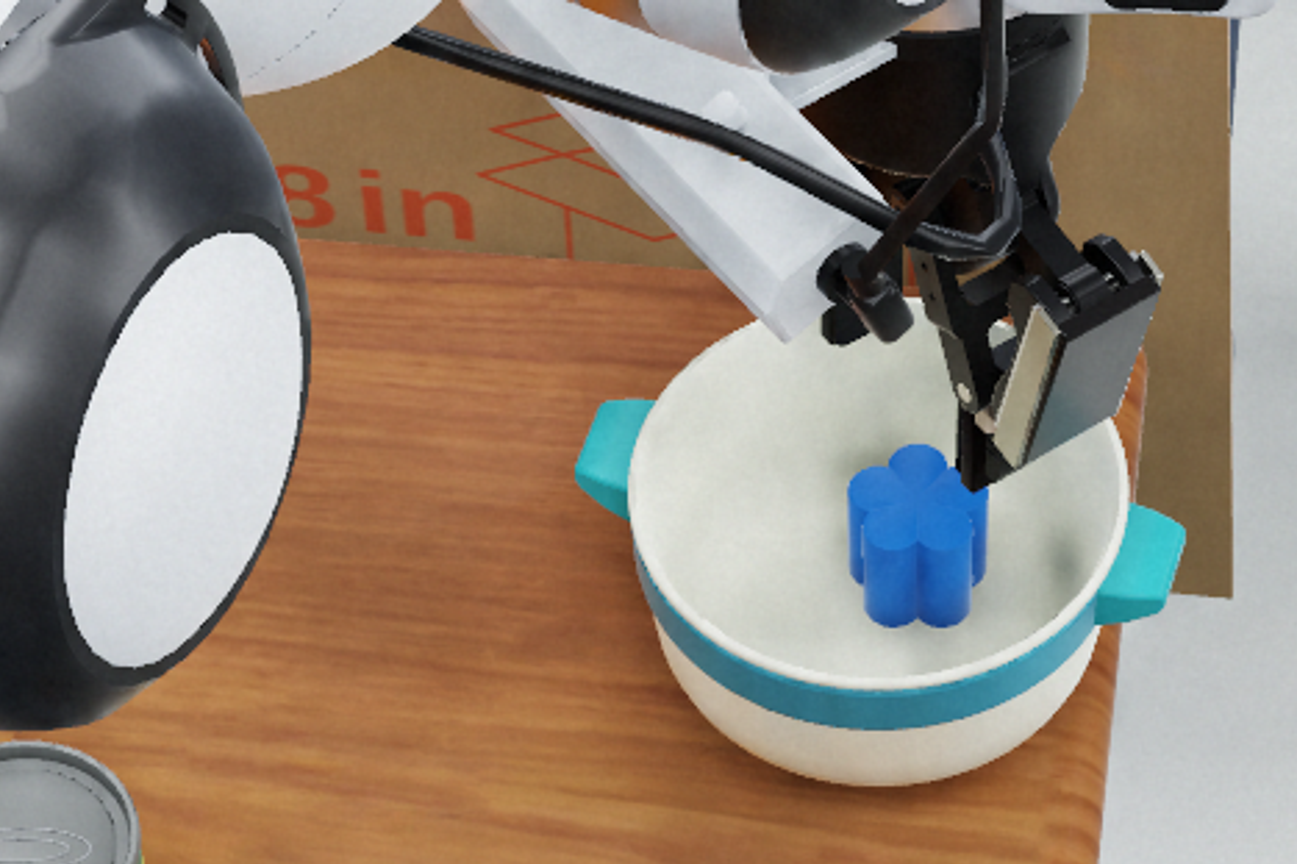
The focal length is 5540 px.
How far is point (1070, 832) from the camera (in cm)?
147.6
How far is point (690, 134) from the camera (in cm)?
122.2
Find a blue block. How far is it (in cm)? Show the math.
Position in the image: (904, 573)
Edge pixels: (917, 444), (917, 619)
Span in pixels = 619 - 444 = 175 px
Physical span ≈ 4.8 cm
Depth = focal length × physical span / span in pixels = 5540 × 4.8 / 175 = 152.0 cm
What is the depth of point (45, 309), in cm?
79.1
